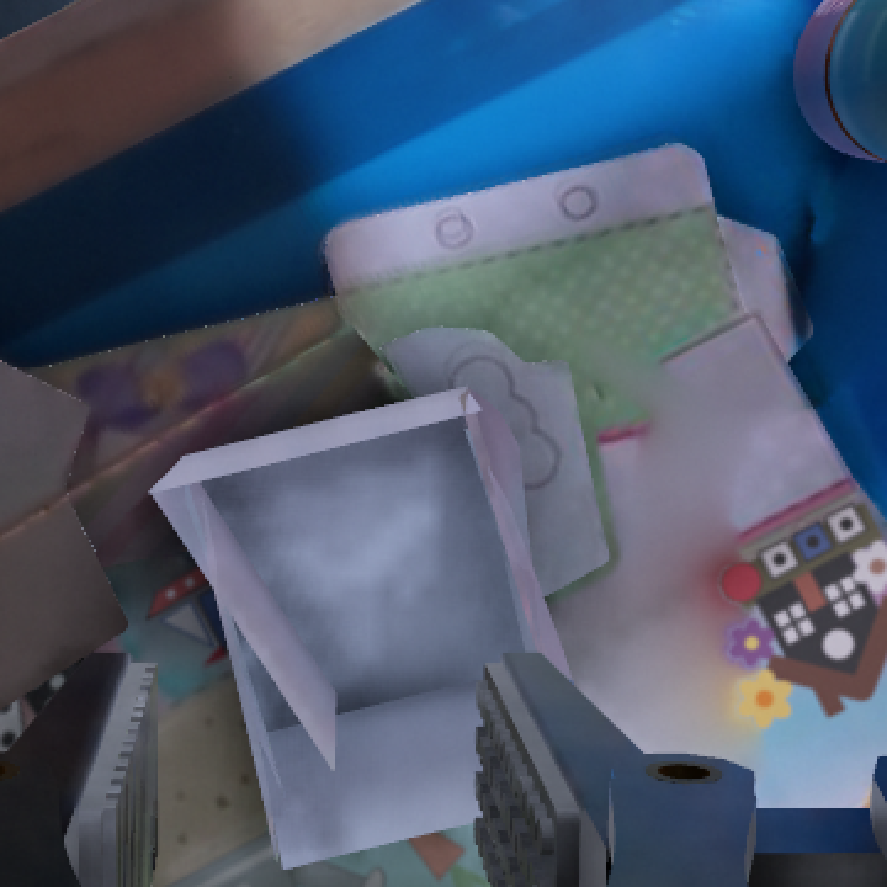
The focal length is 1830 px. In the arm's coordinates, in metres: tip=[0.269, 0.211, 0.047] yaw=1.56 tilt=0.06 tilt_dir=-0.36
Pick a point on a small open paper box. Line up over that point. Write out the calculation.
Small open paper box: pixel (425, 506)
Where the gripper would land: (316, 554)
Offset right in the picture ≈ 0.018 m
Offset up in the picture ≈ 0.008 m
Picture right, in the arm's axes = (cos(yaw), sin(yaw)) = (cos(1.56), sin(1.56)) = (0.011, 1.000)
Picture up, in the arm's axes = (-sin(yaw), cos(yaw)) = (-1.000, 0.011)
Move = offset right · picture right + offset up · picture up = 0.018 · (0.011, 1.000) + 0.008 · (-1.000, 0.011) = (-0.008, 0.018) m
New position = tip + move = (0.269, 0.211) + (-0.008, 0.018) = (0.261, 0.229) m
Distance to move = √((-0.008)² + 0.018²) = 0.01970 m
Lined up before the move (within 0.02 m)? 0.01970 < 0.02, so yes
